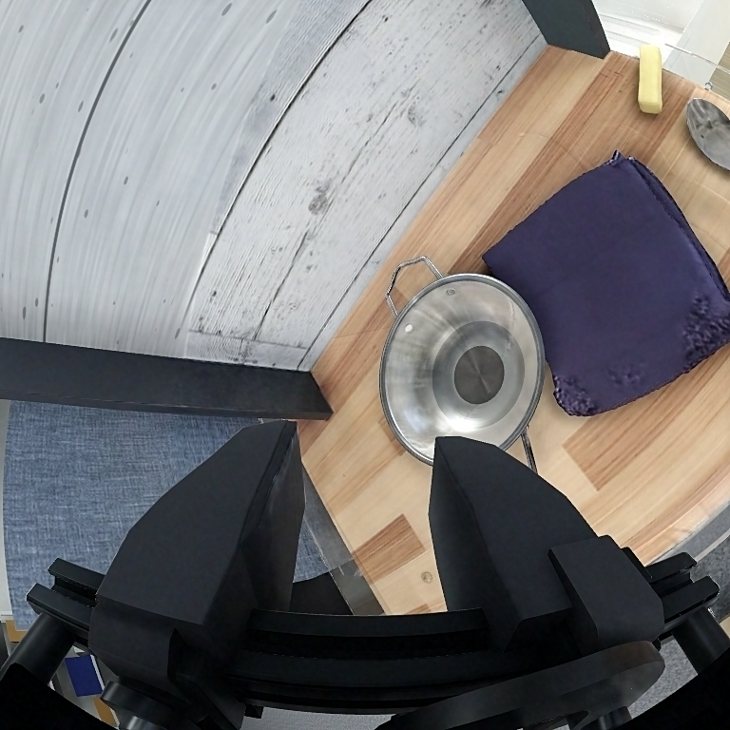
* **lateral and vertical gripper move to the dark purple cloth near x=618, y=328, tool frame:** Right by 11.6 cm / up by 2.3 cm.
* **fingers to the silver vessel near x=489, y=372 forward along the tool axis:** 11.7 cm.
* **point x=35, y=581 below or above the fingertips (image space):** Below.
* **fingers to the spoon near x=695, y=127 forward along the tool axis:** 6.5 cm.
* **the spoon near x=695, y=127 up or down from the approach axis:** Up.
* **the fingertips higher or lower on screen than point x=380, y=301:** Lower.
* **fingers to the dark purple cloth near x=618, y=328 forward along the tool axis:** 7.4 cm.
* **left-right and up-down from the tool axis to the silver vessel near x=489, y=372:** Right by 6.6 cm / down by 1.1 cm.
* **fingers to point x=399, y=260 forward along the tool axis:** 19.0 cm.
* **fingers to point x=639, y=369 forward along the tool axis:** 5.9 cm.
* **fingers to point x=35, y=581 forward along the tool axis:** 1.5 cm.
